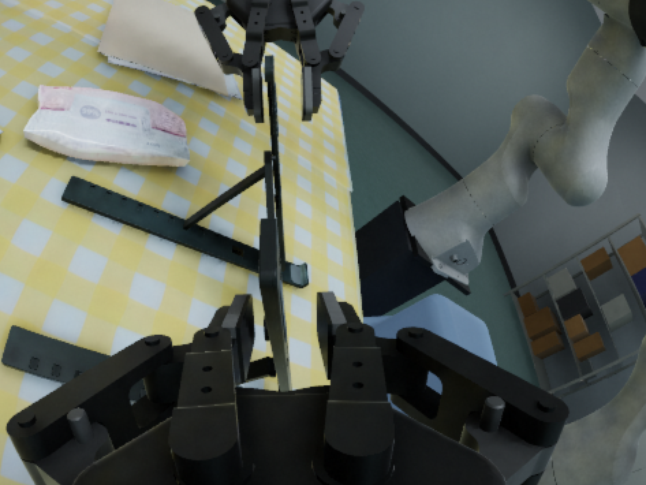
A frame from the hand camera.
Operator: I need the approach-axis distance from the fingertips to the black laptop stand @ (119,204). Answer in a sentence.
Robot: The approach depth from the fingertips to the black laptop stand @ (119,204) is about 17.0 centimeters.
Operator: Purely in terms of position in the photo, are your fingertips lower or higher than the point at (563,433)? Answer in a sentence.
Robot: The fingertips are higher in the photo.
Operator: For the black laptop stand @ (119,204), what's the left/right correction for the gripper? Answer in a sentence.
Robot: The lateral offset of the black laptop stand @ (119,204) from the gripper fingertips is 15.1 centimeters to the left.
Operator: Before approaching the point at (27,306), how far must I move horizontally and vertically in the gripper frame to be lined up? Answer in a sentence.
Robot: The gripper should go 18.8 centimeters to the left and 2.0 centimeters down.
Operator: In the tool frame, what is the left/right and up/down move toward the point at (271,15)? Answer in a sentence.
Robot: The alignment correction needed for the point at (271,15) in the tool frame is 1.1 centimeters to the left and 18.4 centimeters up.
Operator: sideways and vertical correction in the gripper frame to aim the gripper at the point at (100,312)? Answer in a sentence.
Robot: The gripper should go 14.4 centimeters to the left and 3.7 centimeters down.
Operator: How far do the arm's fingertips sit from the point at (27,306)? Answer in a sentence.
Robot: The gap between the jaw tips and the point at (27,306) is about 20.0 centimeters.
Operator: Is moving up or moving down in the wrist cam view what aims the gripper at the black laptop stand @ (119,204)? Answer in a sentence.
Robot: To line up on the black laptop stand @ (119,204), the camera view shows the gripper should go up.
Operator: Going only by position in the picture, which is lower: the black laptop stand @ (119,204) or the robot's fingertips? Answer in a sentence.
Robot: The robot's fingertips are lower in the picture.
